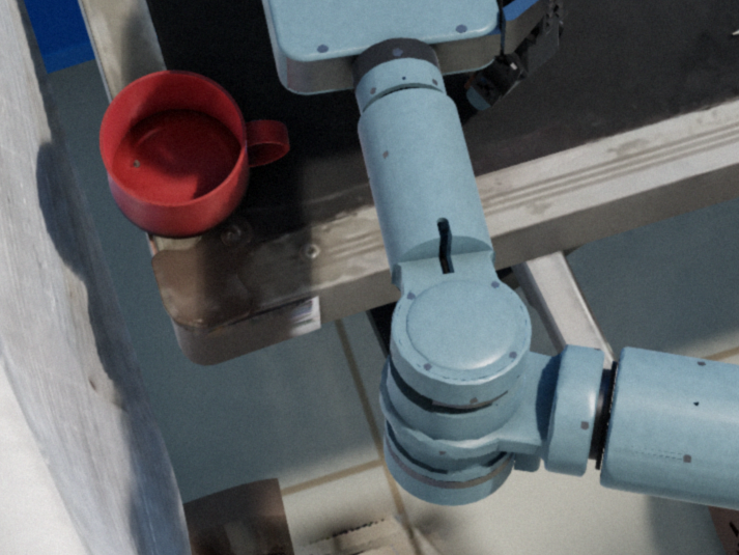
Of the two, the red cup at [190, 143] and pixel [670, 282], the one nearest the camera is the red cup at [190, 143].
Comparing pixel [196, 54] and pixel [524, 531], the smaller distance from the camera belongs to pixel [196, 54].
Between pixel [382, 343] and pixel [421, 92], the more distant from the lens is pixel [382, 343].
